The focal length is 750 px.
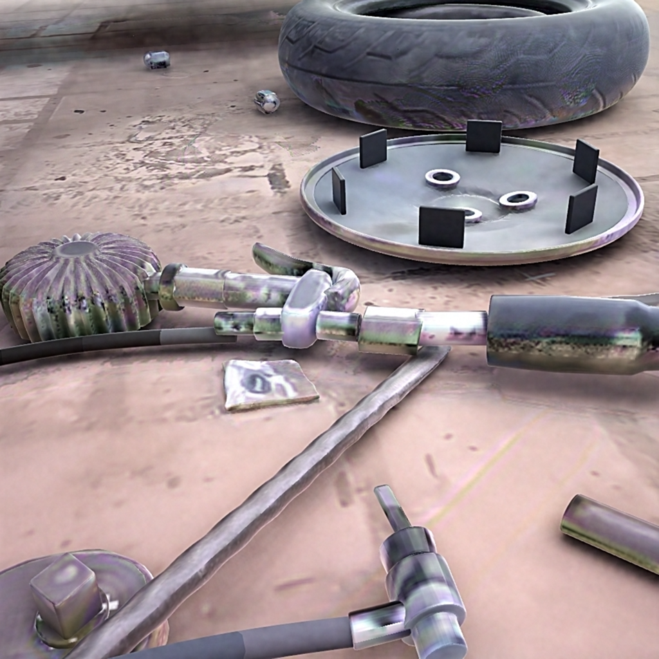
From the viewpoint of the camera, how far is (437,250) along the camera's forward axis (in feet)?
1.25

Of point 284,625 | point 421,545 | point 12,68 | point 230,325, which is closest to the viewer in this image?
point 284,625

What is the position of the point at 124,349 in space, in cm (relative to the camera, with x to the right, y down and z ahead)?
(-9.6, 0.9, 35.0)

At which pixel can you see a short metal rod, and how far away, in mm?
(638,550), 223 mm

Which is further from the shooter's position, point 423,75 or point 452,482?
point 423,75

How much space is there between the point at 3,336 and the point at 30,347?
40 millimetres

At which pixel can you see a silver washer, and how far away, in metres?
(509, 205), 0.459 metres

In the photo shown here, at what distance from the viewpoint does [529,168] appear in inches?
20.06

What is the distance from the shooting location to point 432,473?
0.27 m

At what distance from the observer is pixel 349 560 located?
23.6cm

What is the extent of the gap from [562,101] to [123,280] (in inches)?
15.67

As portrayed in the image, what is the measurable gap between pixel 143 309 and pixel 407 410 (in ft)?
0.46

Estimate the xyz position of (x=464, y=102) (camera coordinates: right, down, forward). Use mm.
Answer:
(103, -174, 574)

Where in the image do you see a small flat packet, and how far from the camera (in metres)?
(244, 383), 0.315 metres

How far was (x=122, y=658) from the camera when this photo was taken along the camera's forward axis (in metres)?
0.17

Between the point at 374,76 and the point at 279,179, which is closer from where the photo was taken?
the point at 279,179

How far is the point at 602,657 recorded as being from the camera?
20.3 cm

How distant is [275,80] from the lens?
2.672 feet

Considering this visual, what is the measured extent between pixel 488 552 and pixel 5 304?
9.58 inches

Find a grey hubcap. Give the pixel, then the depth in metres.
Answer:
(602, 209), 0.437 metres

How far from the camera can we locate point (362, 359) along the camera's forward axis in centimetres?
33.4

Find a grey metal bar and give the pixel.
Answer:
(174, 585)
